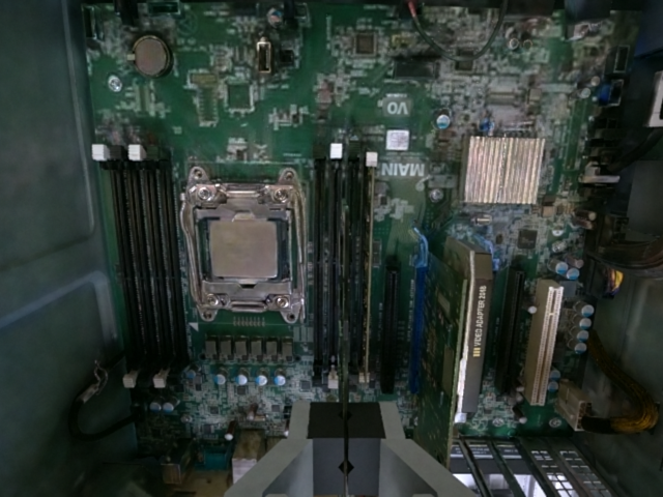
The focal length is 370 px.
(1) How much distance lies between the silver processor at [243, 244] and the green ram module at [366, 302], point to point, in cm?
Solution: 8.5
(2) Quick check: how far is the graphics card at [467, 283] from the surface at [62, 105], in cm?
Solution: 23.7
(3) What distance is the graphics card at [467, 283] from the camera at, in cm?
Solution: 17.8
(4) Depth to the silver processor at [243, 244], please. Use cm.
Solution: 23.5
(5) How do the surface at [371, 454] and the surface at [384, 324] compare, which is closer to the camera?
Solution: surface at [371, 454]
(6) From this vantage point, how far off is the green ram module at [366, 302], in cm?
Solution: 22.7
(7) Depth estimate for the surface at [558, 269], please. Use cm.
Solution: 23.7
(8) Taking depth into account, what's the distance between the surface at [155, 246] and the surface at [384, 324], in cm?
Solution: 15.7
